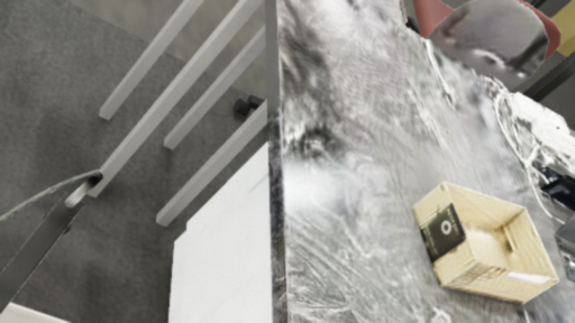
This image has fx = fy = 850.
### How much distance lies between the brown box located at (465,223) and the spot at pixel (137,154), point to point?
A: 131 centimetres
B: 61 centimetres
A

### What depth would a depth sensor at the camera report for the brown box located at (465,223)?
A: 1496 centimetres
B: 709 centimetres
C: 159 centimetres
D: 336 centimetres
C

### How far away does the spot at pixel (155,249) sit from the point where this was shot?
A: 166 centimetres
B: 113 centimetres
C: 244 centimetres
C

